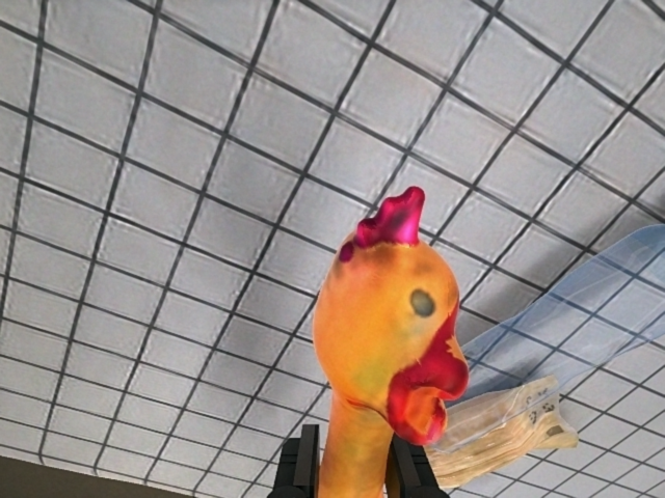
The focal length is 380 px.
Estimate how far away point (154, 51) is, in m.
0.19
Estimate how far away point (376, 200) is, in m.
0.23
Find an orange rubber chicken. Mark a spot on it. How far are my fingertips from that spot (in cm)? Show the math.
Where the fingertips would meet: pixel (351, 456), depth ≈ 15.0 cm
Orange rubber chicken: pixel (381, 363), depth ≈ 10.1 cm
Ahead = object depth − fingertip depth = 10.1 − 15.0 = -4.9 cm
Right of the fingertips ≈ 0.5 cm
Down from the fingertips ≈ -5.1 cm
Straight-line distance = √(ahead² + right² + down²) = √((-4.9)² + 0.5² + (-5.1)²) = 7.1 cm
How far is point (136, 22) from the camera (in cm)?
18.3
